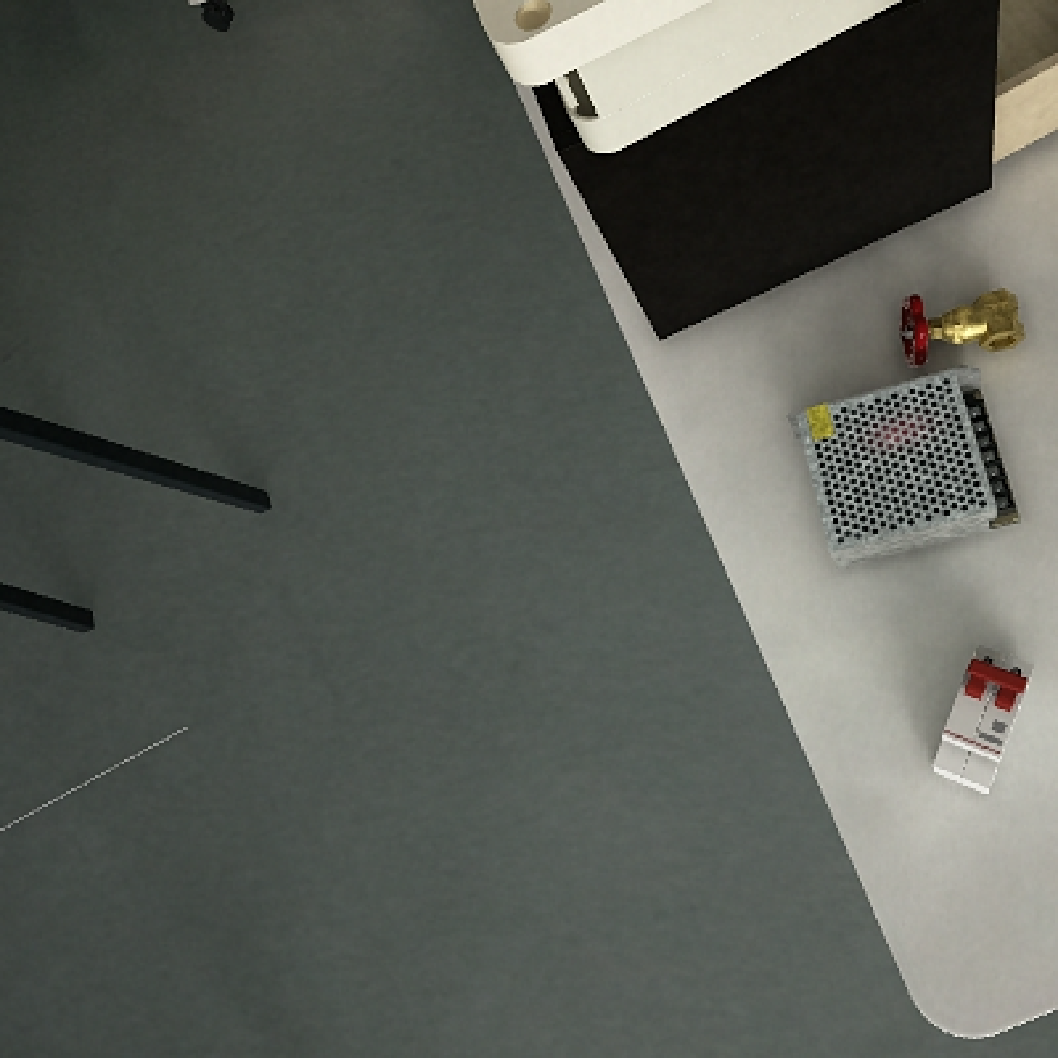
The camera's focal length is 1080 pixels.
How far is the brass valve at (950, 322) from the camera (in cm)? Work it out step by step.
Actual size ≈ 7.8 cm
Edges: (899, 333), (1017, 310)
Size in pixels = √((1017 − 899)² + (333 − 310)²) = 120 px
Depth = focal length × actual size / size in pixels = 1080 × 7.8 / 120 = 70.2 cm
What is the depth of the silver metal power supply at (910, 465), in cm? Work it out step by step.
Actual size ≈ 12.5 cm
Edges: (814, 492), (996, 442)
Size in pixels = √((996 − 814)² + (492 − 442)²) = 189 px
Depth = focal length × actual size / size in pixels = 1080 × 12.5 / 189 = 71.4 cm
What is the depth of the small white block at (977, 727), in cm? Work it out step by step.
Actual size ≈ 8.0 cm
Edges: (957, 782), (1005, 656)
Size in pixels = √((1005 − 957)² + (782 − 656)²) = 135 px
Depth = focal length × actual size / size in pixels = 1080 × 8.0 / 135 = 64.0 cm
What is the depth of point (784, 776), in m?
1.420
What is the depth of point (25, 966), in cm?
161.3
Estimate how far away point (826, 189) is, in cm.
71.9
